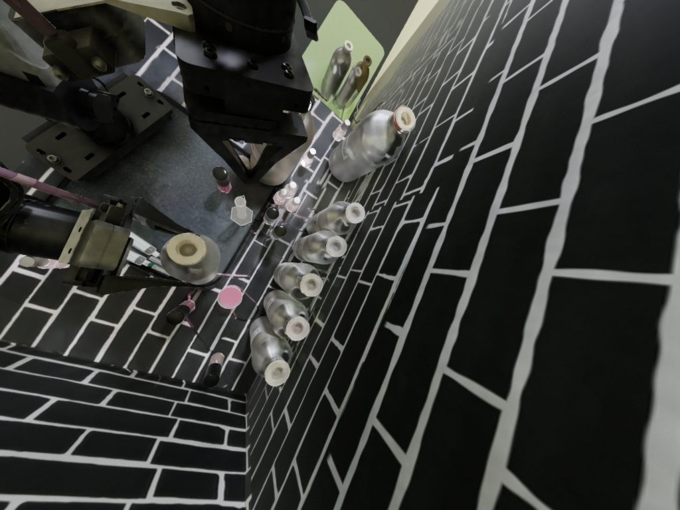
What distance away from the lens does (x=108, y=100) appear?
0.883 ft

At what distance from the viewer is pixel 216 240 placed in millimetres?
441

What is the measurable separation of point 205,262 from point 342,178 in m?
0.39

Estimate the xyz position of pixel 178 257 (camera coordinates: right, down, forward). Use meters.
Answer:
(-0.168, 0.003, 0.214)

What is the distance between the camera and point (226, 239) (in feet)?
1.47

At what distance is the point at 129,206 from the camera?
0.24 m

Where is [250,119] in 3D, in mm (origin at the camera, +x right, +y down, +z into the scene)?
(-52, -79, 121)

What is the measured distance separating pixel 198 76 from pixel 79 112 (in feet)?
0.99

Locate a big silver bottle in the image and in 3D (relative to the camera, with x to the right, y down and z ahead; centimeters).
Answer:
(368, 154), at (5.3, -19.0, 38.9)

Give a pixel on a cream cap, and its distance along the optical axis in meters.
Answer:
(184,249), 0.227 meters

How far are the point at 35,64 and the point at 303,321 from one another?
15.15 inches

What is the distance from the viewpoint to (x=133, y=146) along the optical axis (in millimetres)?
369

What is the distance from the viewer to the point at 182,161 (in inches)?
16.36

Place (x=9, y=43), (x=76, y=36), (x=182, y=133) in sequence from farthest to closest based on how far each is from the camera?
(x=182, y=133) > (x=9, y=43) > (x=76, y=36)

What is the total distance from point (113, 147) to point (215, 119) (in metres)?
0.39

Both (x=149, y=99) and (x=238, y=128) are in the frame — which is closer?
(x=238, y=128)

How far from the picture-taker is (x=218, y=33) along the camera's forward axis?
0.10m

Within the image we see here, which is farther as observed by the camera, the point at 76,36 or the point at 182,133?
the point at 182,133

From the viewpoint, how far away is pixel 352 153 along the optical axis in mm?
424
